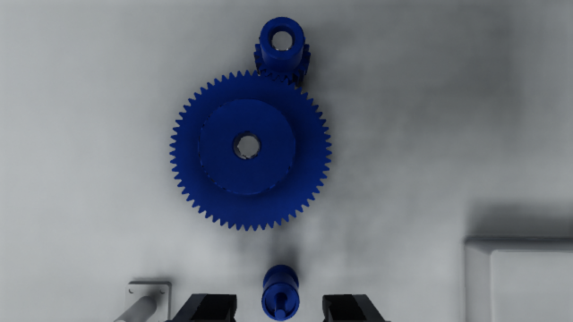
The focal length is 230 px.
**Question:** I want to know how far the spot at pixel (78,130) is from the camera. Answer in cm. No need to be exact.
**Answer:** 10 centimeters

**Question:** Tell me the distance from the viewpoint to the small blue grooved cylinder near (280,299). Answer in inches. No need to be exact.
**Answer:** 3 inches

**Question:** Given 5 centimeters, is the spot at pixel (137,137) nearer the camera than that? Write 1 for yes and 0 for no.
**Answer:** 0

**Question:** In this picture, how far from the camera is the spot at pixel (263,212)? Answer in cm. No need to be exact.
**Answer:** 9 centimeters

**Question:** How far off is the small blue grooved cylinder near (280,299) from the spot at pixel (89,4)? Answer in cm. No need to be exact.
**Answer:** 15 centimeters

